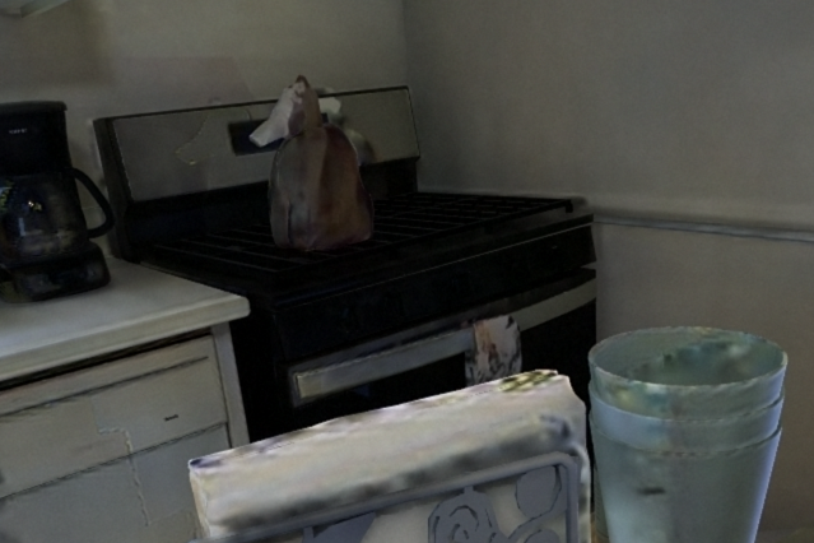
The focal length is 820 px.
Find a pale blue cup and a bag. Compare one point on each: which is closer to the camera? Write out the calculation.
Pale blue cup: pixel (698, 383), depth: about 43.7 cm
Bag: pixel (331, 194), depth: about 140.7 cm
Depths: 43.7 < 140.7
Answer: pale blue cup
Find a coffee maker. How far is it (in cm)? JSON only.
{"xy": [26, 147], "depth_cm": 136.1}
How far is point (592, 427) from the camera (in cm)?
40.5
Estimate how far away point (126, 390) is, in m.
1.227
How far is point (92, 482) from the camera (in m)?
1.235
